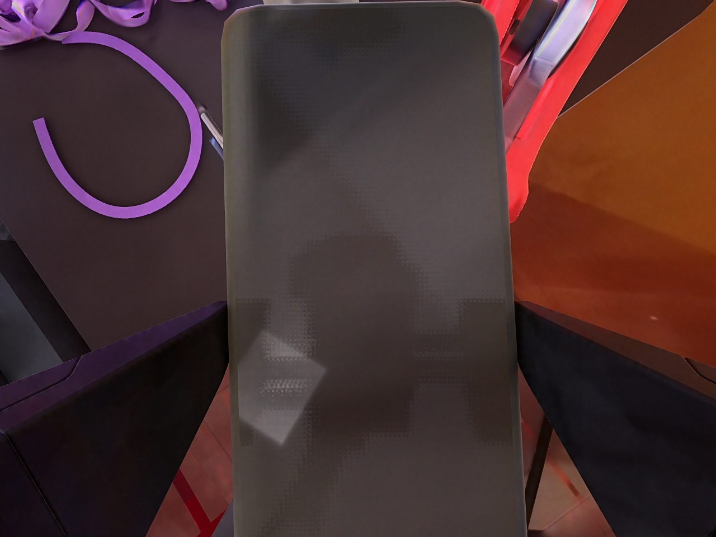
[INFO] the point at (451, 405) depth estimate: 7.6 centimetres
[INFO] depth reading for the dark grey phone at (370, 272): 7.7 centimetres
[INFO] camera depth of the point at (548, 348): 6.7 centimetres
[INFO] the point at (366, 86) range from camera: 7.9 centimetres
[INFO] lens-to-point at (44, 333) distance: 20.8 centimetres
